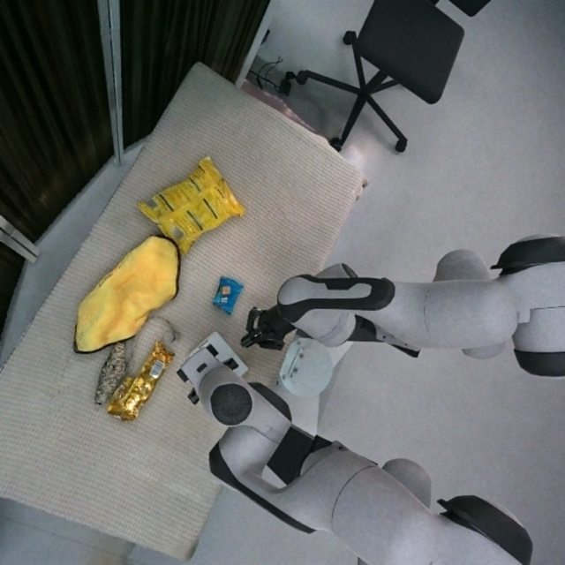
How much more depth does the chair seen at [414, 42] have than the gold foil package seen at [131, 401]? Approximately 80.5 cm
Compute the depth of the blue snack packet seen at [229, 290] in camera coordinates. Approximately 113.1 cm
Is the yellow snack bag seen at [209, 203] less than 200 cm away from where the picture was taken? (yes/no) Yes
